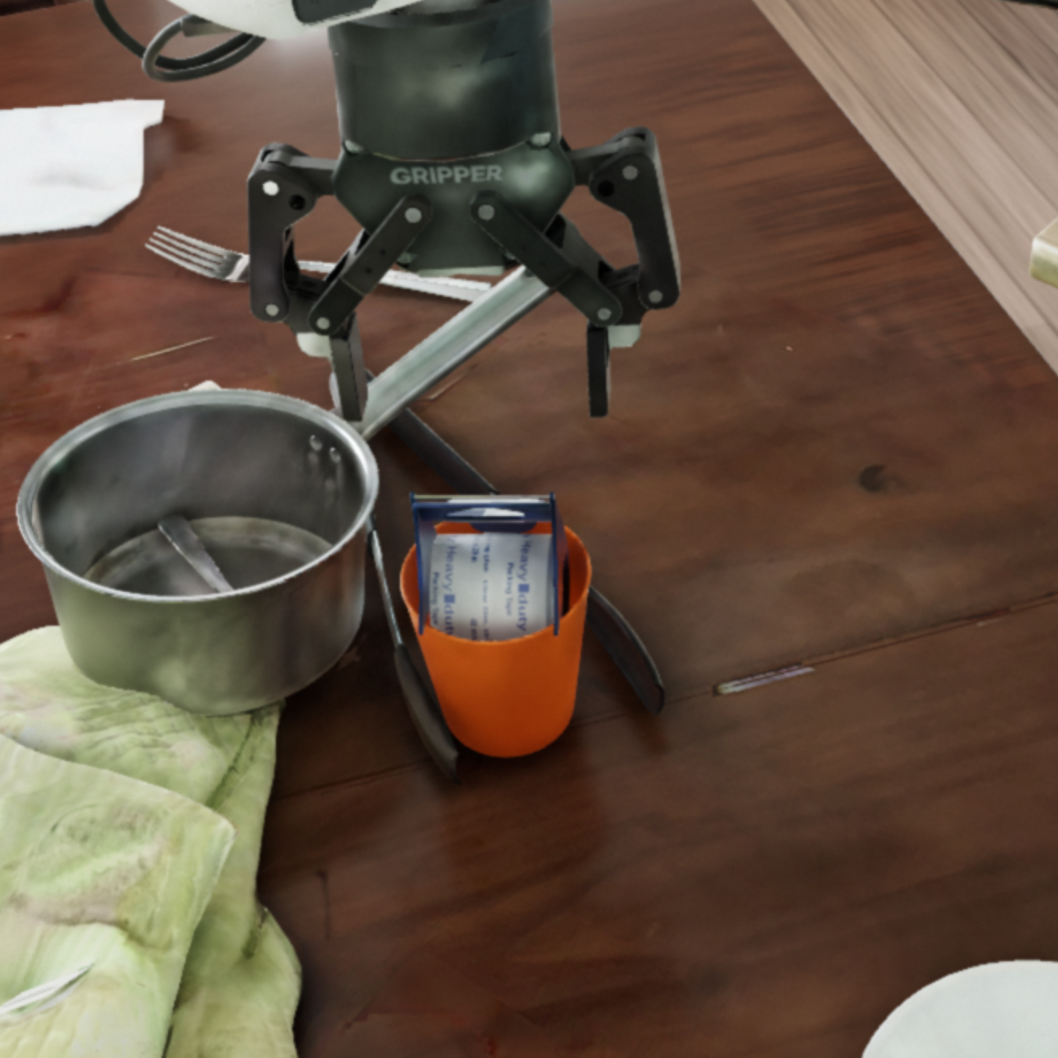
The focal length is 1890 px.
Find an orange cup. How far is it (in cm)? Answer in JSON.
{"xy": [507, 683], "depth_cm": 75.8}
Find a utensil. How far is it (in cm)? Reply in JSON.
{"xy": [433, 734], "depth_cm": 78.5}
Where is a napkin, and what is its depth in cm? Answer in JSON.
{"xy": [94, 163], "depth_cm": 117.8}
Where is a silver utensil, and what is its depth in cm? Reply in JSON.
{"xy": [234, 263], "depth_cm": 108.8}
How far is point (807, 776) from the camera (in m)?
0.78
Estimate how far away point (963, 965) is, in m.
0.71
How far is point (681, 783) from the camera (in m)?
0.79
